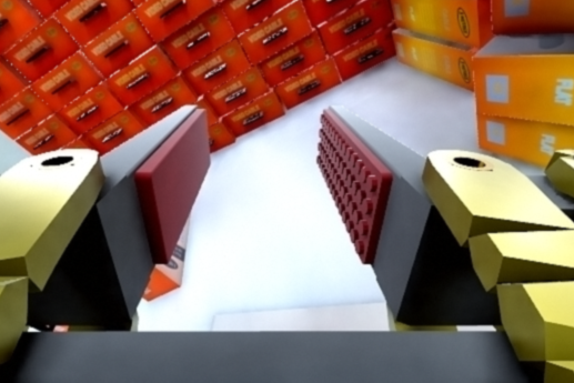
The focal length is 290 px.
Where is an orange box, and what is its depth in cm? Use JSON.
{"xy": [549, 63], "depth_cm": 16.0}
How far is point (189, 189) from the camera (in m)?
0.078
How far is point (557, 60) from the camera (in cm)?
15.6
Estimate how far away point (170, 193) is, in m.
0.062
